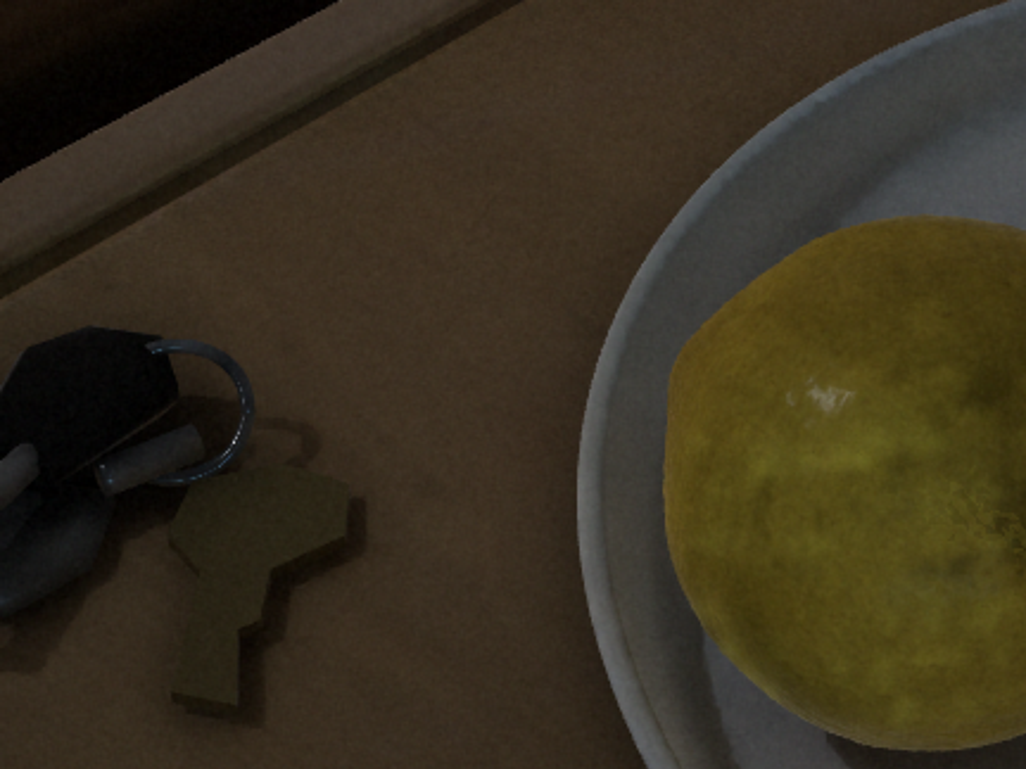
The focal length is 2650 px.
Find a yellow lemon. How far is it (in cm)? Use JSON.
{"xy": [955, 402], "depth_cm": 30.4}
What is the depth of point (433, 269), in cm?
42.7
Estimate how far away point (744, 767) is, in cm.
34.2
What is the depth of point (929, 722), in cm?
31.6
